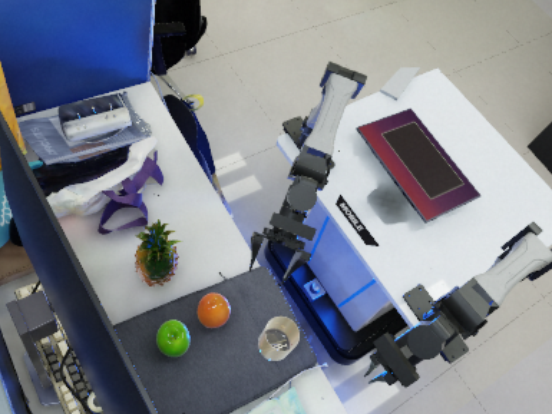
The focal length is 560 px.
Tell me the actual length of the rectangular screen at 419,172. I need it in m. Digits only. 0.35
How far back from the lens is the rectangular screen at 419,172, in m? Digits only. 1.66
